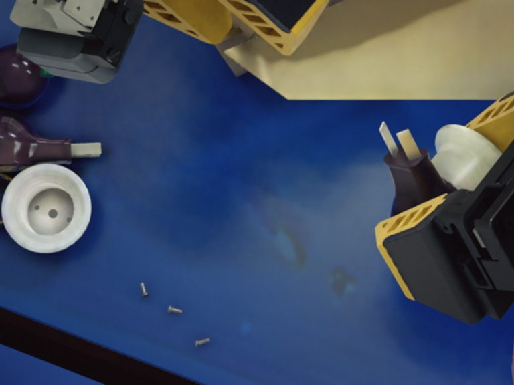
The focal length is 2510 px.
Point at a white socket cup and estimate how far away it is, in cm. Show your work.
Location: (45, 213)
Edges: (6, 228), (86, 188)
Span in pixels = √((86 - 6)² + (228 - 188)²) = 89 px
Actual span ≈ 4.9 cm
Distance = focal length × actual span / span in pixels = 2510 × 4.9 / 89 = 138.2 cm
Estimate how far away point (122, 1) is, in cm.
104.8
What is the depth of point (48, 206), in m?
1.386
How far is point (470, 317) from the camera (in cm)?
116.5
